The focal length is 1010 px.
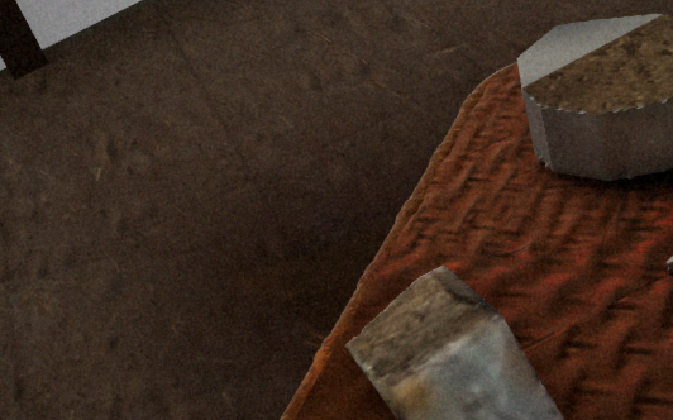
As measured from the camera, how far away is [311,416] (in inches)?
11.76

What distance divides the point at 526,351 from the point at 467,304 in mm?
42

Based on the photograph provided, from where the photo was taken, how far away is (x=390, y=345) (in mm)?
277

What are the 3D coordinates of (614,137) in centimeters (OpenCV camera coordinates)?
(9.2, -2.4, 33.5)

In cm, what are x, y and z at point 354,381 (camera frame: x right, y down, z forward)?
(0.6, 5.2, 30.6)

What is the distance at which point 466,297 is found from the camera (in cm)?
27.1

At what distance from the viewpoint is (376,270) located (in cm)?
34.5

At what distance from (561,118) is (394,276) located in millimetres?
78

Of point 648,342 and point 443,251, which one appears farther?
point 443,251

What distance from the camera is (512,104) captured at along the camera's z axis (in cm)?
40.4

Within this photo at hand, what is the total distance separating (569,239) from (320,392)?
97 mm

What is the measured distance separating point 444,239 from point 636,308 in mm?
73

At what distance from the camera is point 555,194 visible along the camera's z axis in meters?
0.352

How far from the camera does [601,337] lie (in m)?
0.295

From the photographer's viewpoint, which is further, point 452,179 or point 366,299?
point 452,179

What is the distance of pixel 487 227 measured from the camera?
348 mm

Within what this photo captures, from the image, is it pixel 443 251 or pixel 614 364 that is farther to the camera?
pixel 443 251
